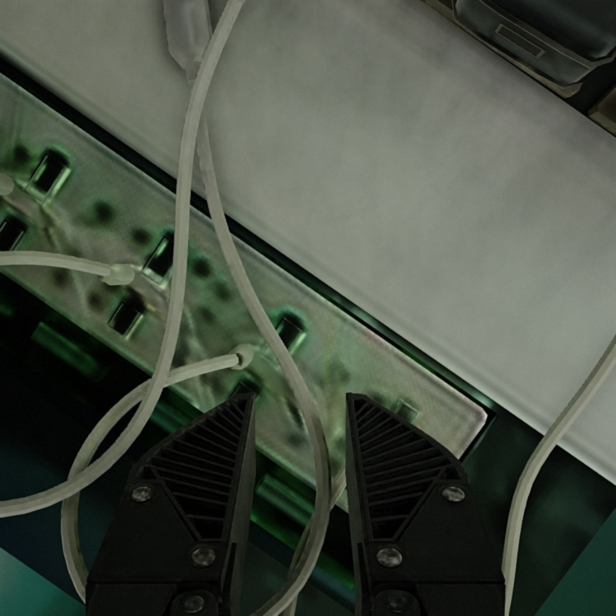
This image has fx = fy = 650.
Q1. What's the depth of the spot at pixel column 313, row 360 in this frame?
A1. ~9.2 inches

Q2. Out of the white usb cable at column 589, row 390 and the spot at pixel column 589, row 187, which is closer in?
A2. The white usb cable at column 589, row 390

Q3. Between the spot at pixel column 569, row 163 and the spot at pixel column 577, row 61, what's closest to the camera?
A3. The spot at pixel column 577, row 61

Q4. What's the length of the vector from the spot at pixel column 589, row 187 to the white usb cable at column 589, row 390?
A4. ~3.1 inches

